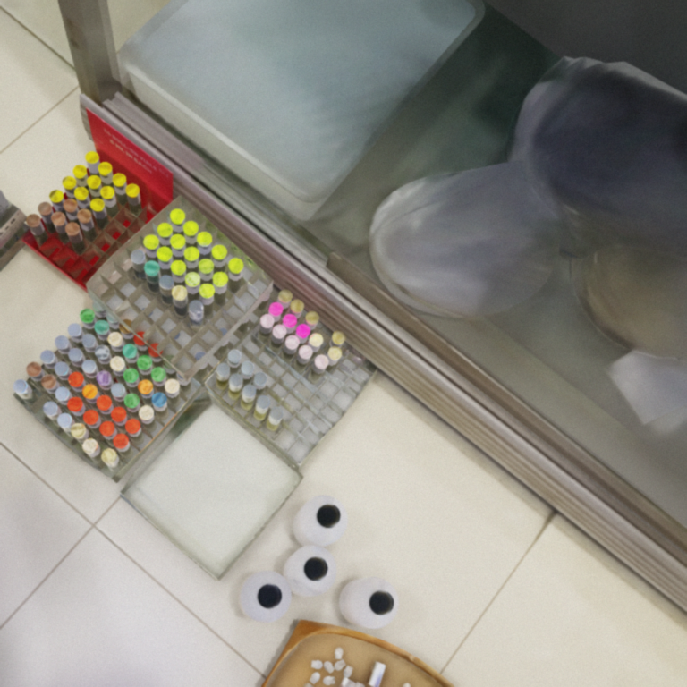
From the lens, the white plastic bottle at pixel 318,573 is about 32.9 inches away.
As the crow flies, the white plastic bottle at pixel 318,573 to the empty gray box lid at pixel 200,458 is 9.0 inches.
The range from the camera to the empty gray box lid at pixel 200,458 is 38.9 inches.
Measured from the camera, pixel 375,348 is 37.4 inches away.
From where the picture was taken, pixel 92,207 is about 38.3 inches away.
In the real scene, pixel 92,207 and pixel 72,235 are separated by 1.6 inches, point to point.
